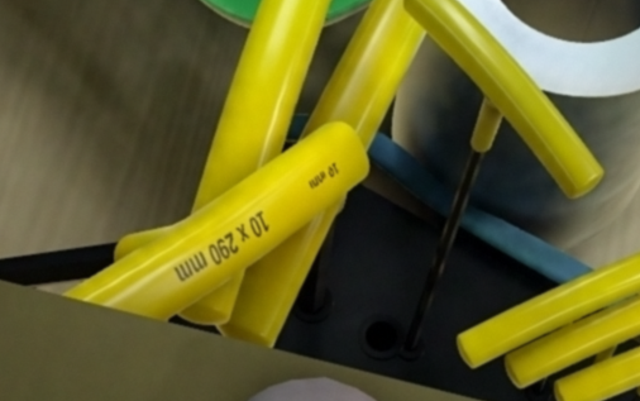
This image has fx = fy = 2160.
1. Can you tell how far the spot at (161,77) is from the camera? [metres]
0.856
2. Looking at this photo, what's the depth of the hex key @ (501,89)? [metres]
0.605
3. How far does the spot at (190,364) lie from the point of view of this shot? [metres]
0.480
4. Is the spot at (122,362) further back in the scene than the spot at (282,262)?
no
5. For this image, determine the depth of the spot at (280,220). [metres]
0.593
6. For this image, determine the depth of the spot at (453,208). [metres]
0.683
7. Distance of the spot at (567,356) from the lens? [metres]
0.697
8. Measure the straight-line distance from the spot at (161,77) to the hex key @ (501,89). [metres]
0.276
